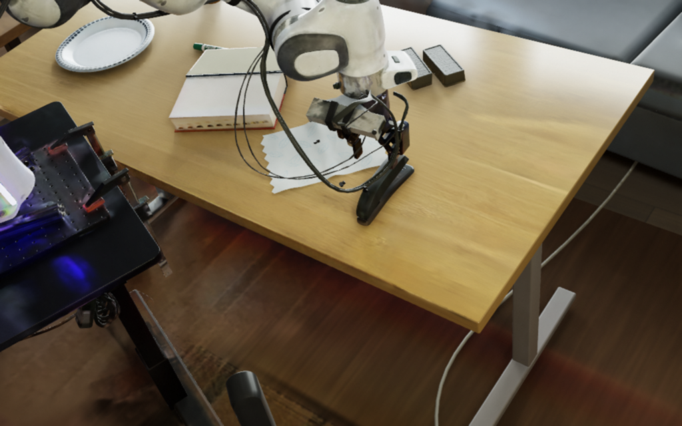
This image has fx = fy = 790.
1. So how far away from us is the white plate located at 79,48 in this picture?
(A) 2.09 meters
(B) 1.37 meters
A
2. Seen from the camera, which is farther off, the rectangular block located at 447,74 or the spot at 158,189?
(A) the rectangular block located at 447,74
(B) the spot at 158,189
B
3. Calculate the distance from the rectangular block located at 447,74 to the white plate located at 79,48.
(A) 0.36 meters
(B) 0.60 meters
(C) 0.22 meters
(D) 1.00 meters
D
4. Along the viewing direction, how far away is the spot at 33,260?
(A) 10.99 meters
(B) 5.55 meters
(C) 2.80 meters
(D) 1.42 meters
D
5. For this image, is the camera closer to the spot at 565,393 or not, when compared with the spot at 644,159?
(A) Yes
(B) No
A
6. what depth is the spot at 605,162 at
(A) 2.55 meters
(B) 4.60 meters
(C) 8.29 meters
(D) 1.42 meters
A
